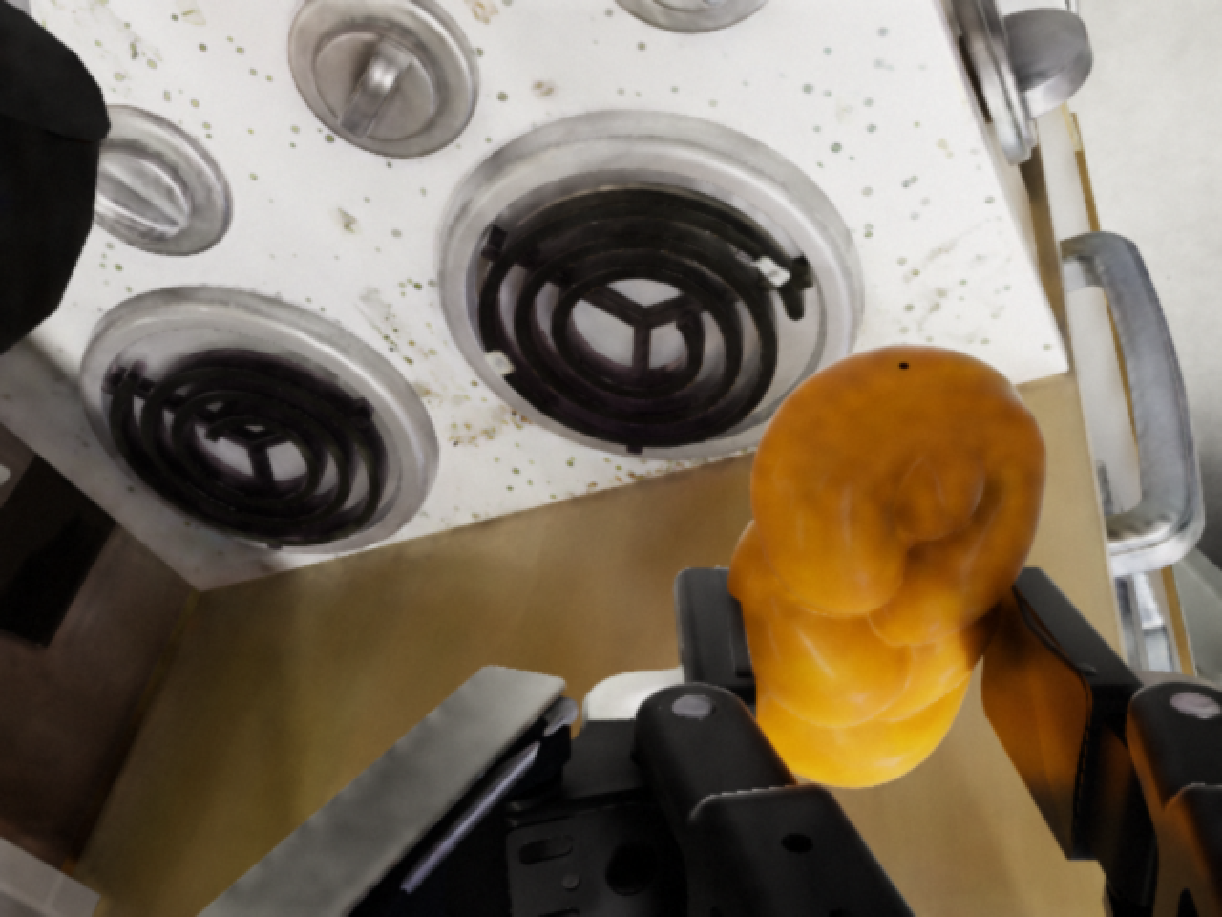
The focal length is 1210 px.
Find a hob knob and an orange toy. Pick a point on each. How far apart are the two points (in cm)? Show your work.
Hob knob: at (359, 69), depth: about 32.9 cm
Orange toy: at (867, 579), depth: about 14.0 cm
Gap across the image: about 15.5 cm
Depth gap = 32.9 - 14.0 = 18.9 cm
Straight-line distance = sqrt(gap across the image^2 + depth gap^2) = sqrt(15.5^2 + 18.9^2) = 24.4 cm
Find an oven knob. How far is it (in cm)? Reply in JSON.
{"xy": [1032, 60], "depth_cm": 35.8}
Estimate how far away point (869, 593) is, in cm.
14.2
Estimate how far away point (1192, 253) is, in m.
1.003
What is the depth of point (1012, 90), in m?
0.349
